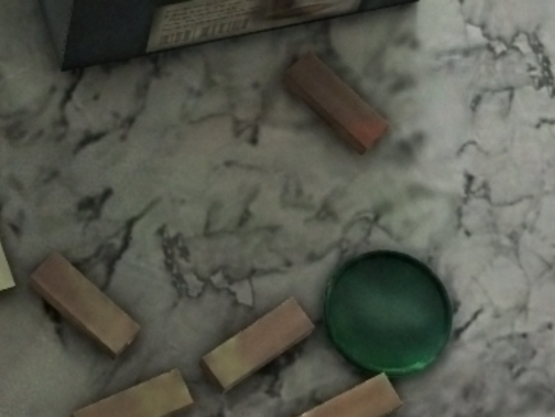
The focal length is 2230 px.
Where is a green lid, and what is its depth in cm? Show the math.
Position in the image: (368, 296)
Edges: (340, 267), (433, 360)
Size in the image = √((433 − 340)² + (360 − 267)²) = 132 px
Actual size ≈ 8.7 cm
Distance from the camera = focal length × actual size ÷ size in the image = 2230 × 8.7 ÷ 132 = 147.0 cm
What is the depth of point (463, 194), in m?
1.513
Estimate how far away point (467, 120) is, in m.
1.530
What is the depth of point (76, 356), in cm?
143.3
